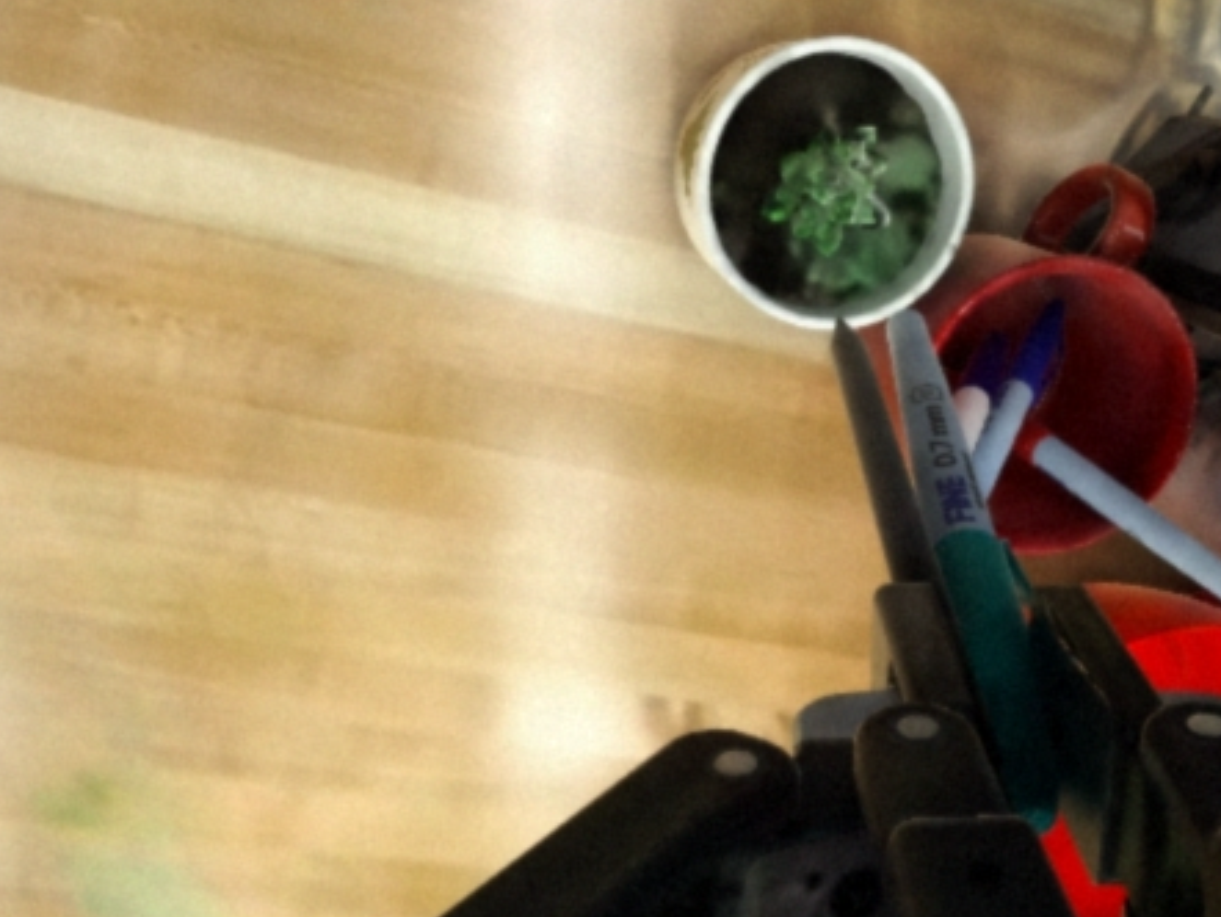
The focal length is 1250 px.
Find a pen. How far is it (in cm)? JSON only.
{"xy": [940, 448], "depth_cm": 20.7}
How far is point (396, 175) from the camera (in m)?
0.379
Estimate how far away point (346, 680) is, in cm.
42.5
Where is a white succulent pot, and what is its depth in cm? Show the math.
Pixel: (846, 186)
Opposite edges: (674, 182), (975, 182)
Size in the image = 975 - 674 = 301 px
Physical size ~ 8.8 cm
Distance from the camera = focal length * physical size / size in the image = 1250 * 8.8 / 301 = 36.5 cm
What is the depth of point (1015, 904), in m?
0.089
